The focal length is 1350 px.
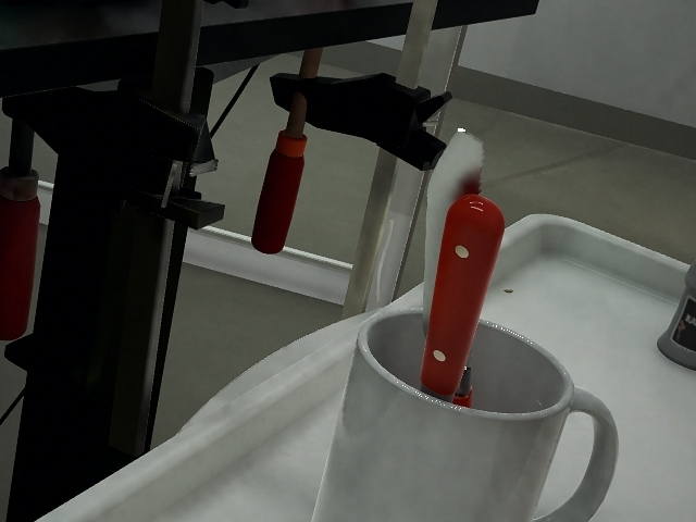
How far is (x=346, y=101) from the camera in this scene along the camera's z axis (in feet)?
2.423

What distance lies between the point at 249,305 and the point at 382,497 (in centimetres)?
198.2

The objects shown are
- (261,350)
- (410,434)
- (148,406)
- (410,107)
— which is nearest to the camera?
(410,434)

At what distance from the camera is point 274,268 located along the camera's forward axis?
8.259ft

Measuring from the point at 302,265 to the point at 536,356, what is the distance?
199.8 cm

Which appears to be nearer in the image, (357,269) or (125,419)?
(125,419)

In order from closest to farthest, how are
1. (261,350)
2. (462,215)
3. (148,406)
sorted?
1. (462,215)
2. (148,406)
3. (261,350)

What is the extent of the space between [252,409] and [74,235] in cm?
17.4

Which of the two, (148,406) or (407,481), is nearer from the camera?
(407,481)

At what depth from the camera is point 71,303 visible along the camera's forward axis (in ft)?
2.323

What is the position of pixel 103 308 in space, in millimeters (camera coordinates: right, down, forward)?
(-128, 25, 705)

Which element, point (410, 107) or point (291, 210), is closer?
point (410, 107)

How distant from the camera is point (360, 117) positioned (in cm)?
73.6

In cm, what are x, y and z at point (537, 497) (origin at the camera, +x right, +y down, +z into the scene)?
(6.9, 8.6, 49.1)

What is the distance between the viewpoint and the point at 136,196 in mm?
567

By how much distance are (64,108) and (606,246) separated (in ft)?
1.405

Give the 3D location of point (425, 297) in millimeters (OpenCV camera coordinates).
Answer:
(26, 12, 450)

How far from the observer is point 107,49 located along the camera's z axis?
1.704 feet

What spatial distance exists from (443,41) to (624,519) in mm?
1785

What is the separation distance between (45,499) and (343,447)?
317 mm

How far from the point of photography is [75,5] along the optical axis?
55.1cm

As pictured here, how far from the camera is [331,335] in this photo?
2.367 feet

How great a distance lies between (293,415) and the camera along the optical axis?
605 mm
